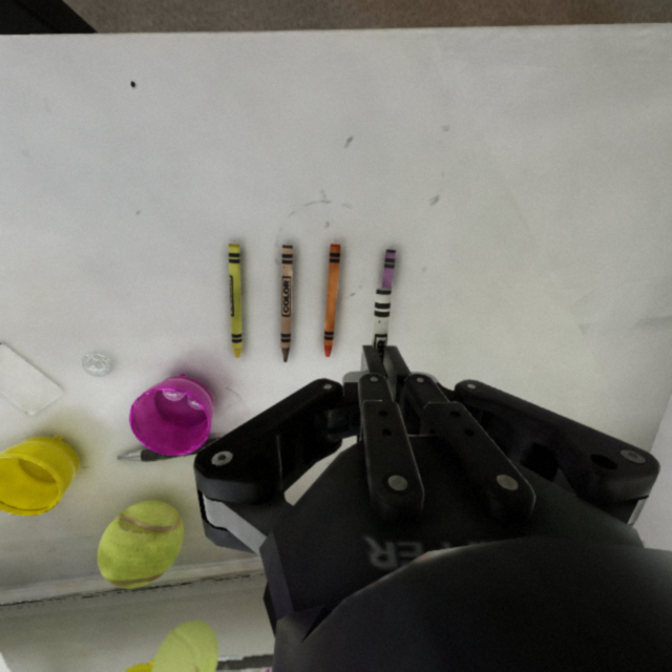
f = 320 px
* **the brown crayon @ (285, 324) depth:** 246 mm
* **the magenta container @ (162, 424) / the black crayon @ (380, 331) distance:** 206 mm
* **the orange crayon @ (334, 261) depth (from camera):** 232 mm
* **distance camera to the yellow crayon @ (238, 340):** 248 mm
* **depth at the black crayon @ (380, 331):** 161 mm
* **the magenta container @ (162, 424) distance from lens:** 260 mm
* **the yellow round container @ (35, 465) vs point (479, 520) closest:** Point (479, 520)
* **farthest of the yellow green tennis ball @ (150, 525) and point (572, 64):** The yellow green tennis ball @ (150, 525)
